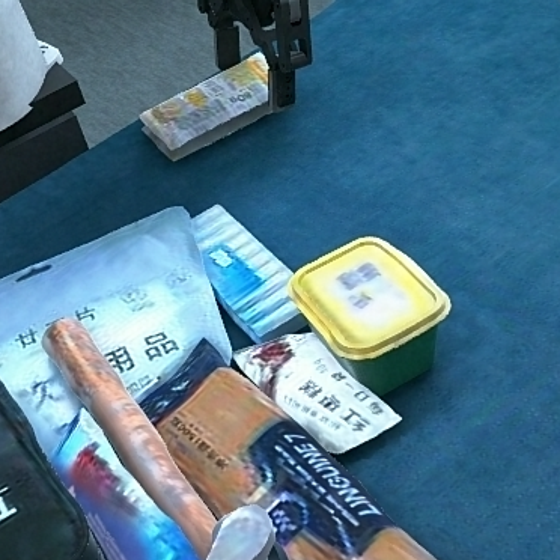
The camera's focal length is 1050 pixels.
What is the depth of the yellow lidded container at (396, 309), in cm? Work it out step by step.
True span: about 9.5 cm
Edges: (329, 254), (426, 370)
Span in pixels = sqrt((426 - 329)^2 + (370 - 254)^2) = 151 px
Depth = focal length * true span / span in pixels = 1050 * 9.5 / 151 = 66.1 cm
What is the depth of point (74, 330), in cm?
69.3
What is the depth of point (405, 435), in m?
0.630
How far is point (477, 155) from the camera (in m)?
0.797
